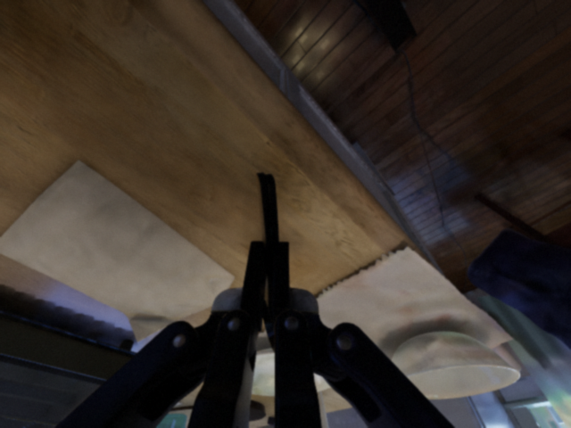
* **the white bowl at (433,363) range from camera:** 0.242 meters.
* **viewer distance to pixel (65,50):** 0.112 meters.
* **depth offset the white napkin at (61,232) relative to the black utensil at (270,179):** 0.086 meters.
